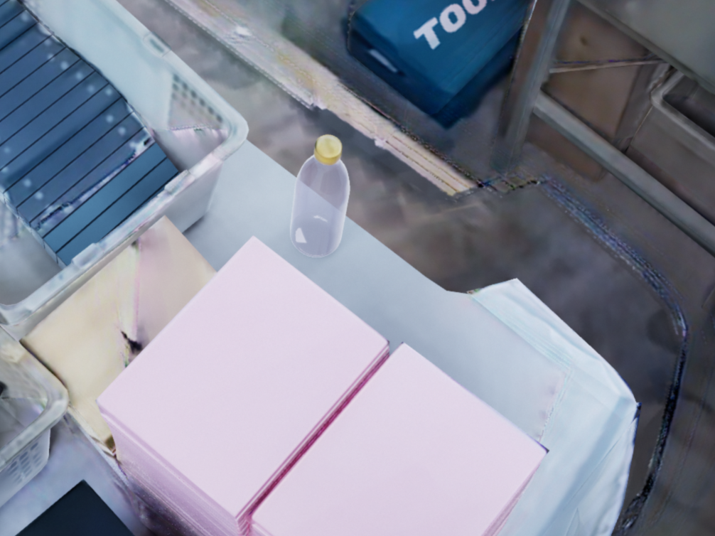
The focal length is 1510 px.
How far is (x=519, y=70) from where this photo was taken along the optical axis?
2.48 m

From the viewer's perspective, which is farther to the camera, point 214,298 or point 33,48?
point 33,48

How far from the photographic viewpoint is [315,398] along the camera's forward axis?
51.02 inches

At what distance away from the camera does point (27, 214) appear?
1.73 m

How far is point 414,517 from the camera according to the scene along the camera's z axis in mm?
1257

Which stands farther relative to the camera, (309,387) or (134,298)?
(134,298)

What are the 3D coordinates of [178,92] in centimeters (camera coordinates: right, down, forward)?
(-20.3, -19.9, 171.1)

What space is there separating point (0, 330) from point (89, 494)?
0.919 feet

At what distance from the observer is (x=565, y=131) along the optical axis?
2581 millimetres

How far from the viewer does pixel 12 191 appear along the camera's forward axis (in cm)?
174.3

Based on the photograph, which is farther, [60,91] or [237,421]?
[60,91]

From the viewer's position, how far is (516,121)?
258.4 cm

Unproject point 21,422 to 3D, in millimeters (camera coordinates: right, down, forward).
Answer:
(-366, 168, 1645)

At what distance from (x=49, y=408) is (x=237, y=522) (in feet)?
1.07

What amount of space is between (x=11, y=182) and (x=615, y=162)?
1.16 meters

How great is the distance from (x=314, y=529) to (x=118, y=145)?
691 mm

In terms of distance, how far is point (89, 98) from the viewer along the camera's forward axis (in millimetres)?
1811
